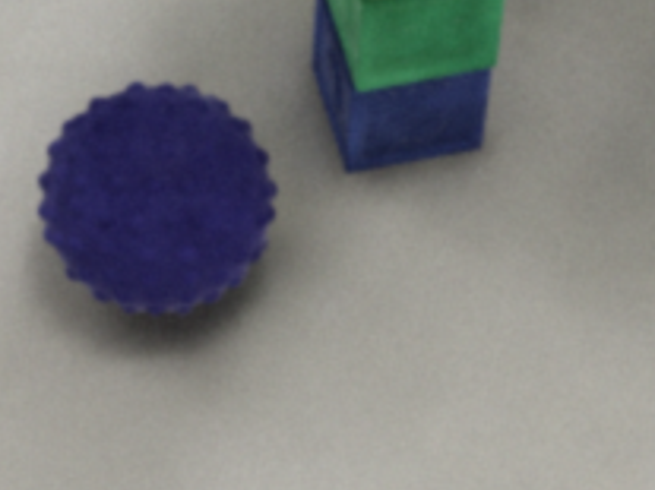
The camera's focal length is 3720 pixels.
In this image, the depth of the point at (397, 412) is roughly 4.4 feet.
The estimated depth of the point at (618, 431) from the camera is 4.4 feet.
Measured from the camera, the green cube seen at (412, 26) is 4.4 feet away.
The purple-blue ball seen at (175, 191) has a depth from the camera of 4.3 feet.
From the purple-blue ball seen at (175, 191) to the green cube seen at (412, 26) it is 0.4 feet.
The camera sees the point at (473, 358) at a depth of 4.5 feet.
In camera coordinates, the point at (621, 121) has a depth of 4.7 feet.
As far as I can tell, the point at (511, 333) is 4.5 feet from the camera.
